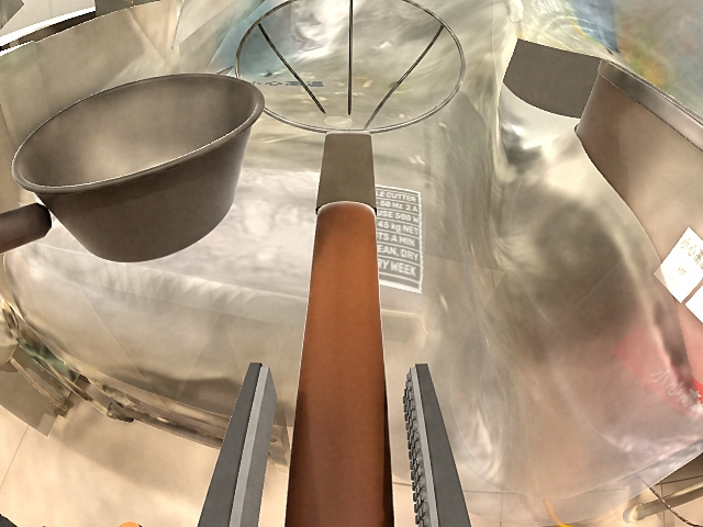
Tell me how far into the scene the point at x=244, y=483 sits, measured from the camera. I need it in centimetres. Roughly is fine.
The depth is 8 centimetres.

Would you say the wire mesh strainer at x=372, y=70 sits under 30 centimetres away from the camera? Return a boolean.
false

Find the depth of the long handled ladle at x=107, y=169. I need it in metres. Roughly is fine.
0.22 metres.

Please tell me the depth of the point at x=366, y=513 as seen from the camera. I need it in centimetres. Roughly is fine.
Its depth is about 10 centimetres.

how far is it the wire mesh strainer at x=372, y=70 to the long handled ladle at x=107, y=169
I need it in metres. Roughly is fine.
Straight line: 0.30 metres.

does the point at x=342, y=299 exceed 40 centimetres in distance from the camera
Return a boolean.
false

